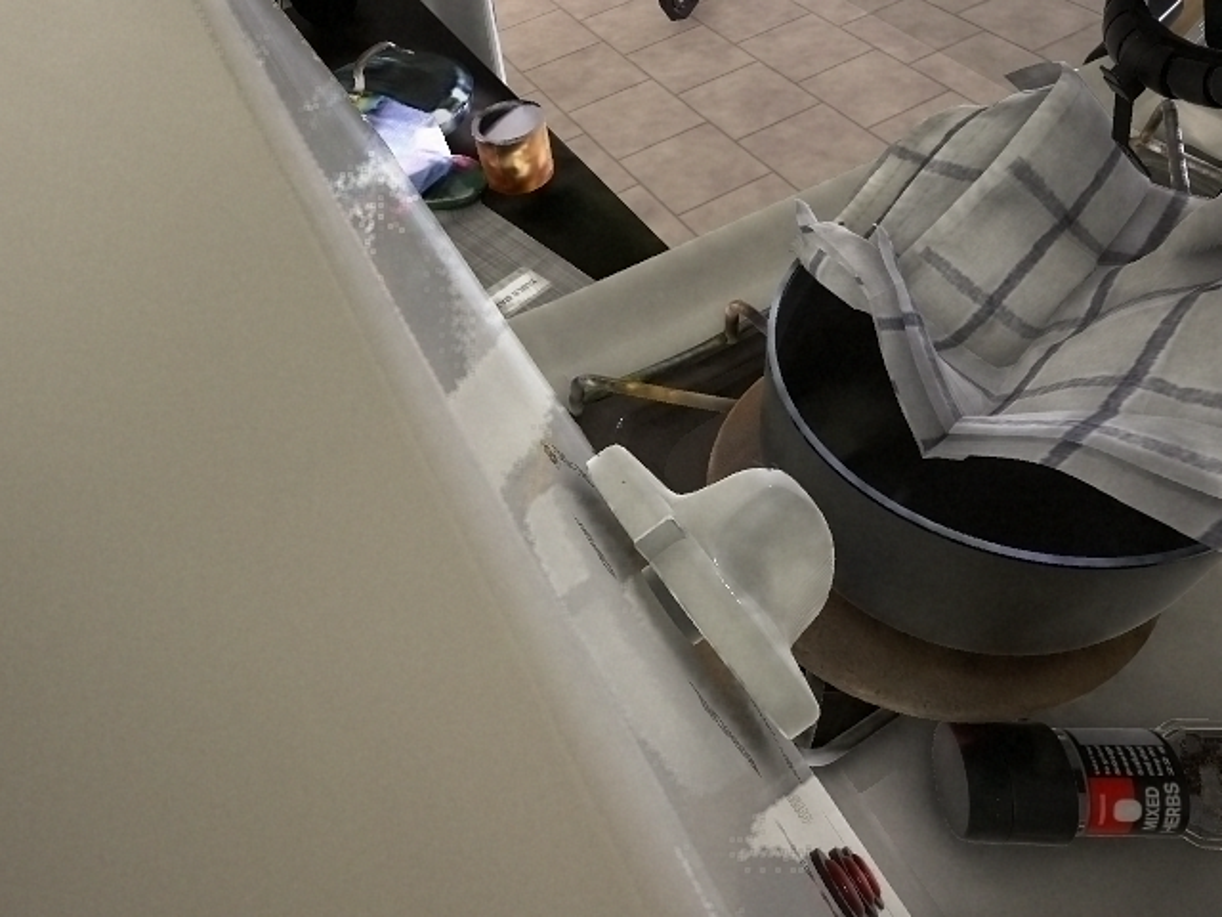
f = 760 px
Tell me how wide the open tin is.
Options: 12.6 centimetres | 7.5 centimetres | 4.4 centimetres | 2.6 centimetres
7.5 centimetres
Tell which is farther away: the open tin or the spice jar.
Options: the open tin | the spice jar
the open tin
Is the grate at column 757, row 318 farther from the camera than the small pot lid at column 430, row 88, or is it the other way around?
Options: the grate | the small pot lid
the small pot lid
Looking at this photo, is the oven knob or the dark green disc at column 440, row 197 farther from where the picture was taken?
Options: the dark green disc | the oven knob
the dark green disc
